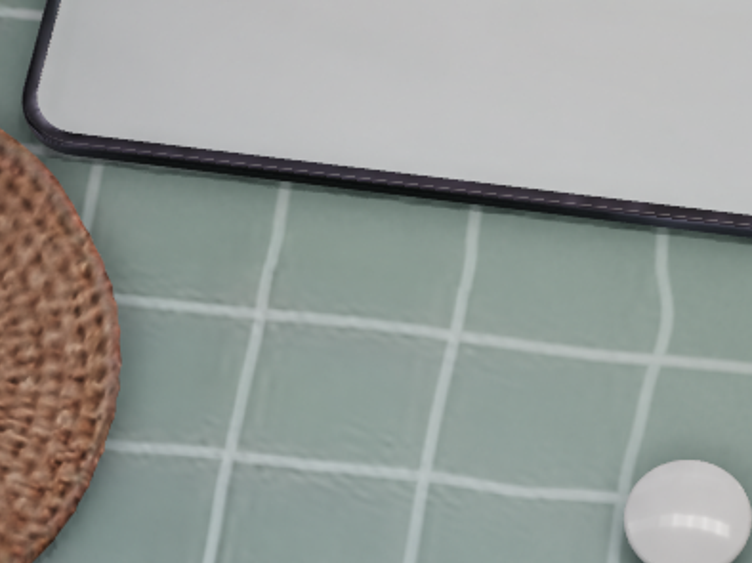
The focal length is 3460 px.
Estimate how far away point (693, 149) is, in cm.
84.5
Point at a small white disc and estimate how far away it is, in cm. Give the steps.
Location: (682, 520)
Edge pixels: (624, 519), (751, 519)
Size in the image = 751 - 624 = 127 px
Physical size ≈ 2.9 cm
Distance from the camera = focal length × physical size / size in the image = 3460 × 2.9 / 127 = 79.0 cm
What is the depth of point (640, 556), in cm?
79.7
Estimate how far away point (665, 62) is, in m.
0.855
